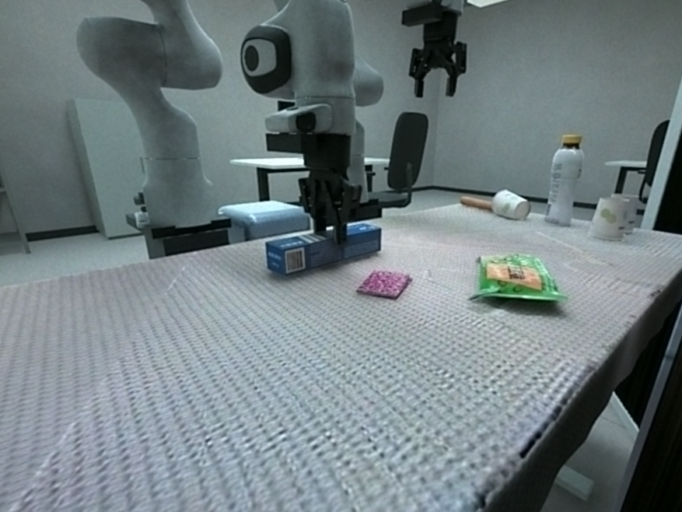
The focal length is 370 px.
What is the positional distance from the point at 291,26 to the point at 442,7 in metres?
0.413

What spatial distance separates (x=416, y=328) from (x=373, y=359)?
0.080 metres

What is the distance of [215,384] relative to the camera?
31.7 centimetres

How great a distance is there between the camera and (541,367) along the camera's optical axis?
32.3 centimetres

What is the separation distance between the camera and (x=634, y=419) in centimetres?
107.5

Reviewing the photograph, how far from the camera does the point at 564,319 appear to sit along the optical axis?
41.3 centimetres

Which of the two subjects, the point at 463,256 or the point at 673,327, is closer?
the point at 463,256

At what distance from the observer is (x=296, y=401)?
291 mm

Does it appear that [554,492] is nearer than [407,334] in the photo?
No

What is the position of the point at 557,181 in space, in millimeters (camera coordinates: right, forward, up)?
(540, 879, 181)

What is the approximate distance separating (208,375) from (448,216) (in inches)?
32.63

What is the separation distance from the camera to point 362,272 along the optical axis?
1.902ft

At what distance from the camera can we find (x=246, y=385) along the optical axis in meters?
0.313

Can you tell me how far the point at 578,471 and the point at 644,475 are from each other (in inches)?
32.34

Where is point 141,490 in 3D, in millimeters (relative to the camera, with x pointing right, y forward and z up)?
(-117, 220, -140)

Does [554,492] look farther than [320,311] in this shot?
Yes

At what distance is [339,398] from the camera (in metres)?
0.293
